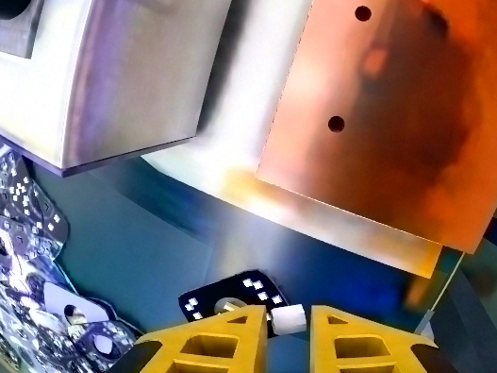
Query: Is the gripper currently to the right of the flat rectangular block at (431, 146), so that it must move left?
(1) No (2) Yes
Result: (1) No
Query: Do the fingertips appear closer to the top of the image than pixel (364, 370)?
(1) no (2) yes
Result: (2) yes
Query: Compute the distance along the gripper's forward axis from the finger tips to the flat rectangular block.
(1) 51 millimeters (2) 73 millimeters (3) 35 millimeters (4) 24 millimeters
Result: (1) 51 millimeters
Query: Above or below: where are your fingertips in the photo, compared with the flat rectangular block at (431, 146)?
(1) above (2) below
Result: (2) below
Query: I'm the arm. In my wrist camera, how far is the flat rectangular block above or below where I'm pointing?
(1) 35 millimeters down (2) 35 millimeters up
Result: (2) 35 millimeters up
